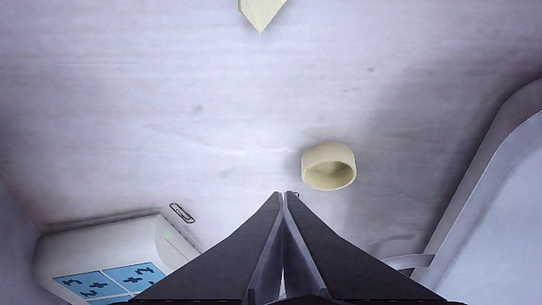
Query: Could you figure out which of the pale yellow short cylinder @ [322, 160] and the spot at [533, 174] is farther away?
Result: The pale yellow short cylinder @ [322, 160], it's more distant.
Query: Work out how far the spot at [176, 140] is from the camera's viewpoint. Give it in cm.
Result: I'd estimate 29 cm.
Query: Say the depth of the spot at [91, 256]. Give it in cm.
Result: Approximately 35 cm.
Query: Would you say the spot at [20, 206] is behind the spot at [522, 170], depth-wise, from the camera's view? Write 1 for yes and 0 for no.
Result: 1
